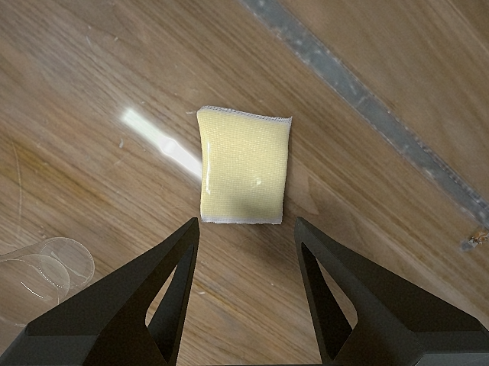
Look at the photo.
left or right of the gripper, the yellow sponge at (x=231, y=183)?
Left.
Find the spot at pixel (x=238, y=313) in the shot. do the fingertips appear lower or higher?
Higher.
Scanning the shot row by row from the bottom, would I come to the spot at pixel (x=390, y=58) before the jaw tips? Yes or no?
No.
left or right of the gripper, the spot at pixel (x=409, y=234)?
Right.
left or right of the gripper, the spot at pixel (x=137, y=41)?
Left.
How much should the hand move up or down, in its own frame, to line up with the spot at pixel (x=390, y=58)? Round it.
9 cm up.
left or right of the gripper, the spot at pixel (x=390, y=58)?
Right.
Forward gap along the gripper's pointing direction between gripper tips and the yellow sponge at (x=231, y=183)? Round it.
5 cm.
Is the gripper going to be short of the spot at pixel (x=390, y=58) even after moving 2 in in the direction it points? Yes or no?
Yes.
